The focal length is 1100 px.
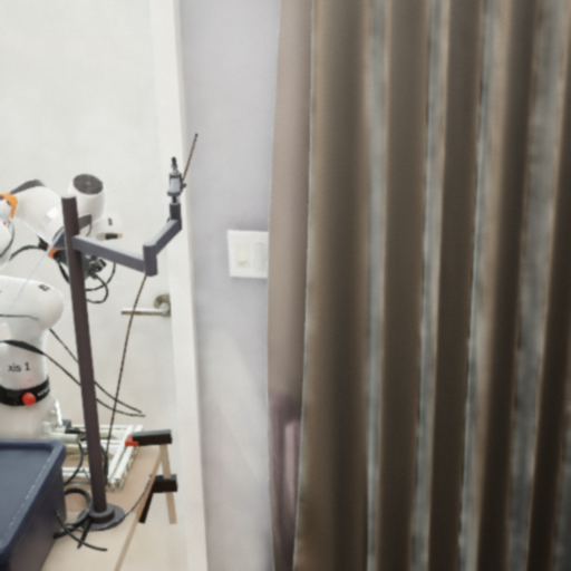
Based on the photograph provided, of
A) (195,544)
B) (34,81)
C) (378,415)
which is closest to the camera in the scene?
(378,415)

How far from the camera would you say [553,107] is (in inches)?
89.96

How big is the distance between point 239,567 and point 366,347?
78.0 centimetres

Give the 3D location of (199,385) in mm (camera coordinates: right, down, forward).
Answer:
(-225, 260, 2854)

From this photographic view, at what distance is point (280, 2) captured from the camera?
2.41m

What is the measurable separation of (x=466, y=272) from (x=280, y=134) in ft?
1.76

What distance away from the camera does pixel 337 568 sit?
2.81 metres

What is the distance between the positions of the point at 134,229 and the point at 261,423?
609 mm

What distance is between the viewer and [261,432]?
2856 millimetres

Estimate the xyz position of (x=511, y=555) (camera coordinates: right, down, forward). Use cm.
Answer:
(57.1, 68.4, 277.4)

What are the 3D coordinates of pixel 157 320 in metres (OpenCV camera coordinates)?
(-0.346, 0.095, 2.976)

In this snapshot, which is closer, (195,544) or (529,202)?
(529,202)

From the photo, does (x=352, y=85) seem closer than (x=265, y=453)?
Yes

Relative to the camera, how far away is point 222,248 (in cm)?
270.7

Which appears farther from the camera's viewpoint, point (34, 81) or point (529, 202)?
point (34, 81)

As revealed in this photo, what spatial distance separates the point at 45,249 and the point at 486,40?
3.612ft

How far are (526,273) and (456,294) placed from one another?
167mm

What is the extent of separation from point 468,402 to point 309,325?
42.8 centimetres

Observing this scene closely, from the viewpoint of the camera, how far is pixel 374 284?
8.430 ft

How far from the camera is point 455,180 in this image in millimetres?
2432

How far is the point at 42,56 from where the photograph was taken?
2.77m

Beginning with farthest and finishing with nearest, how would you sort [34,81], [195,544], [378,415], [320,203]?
[195,544], [34,81], [378,415], [320,203]

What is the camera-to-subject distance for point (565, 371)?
8.450 feet
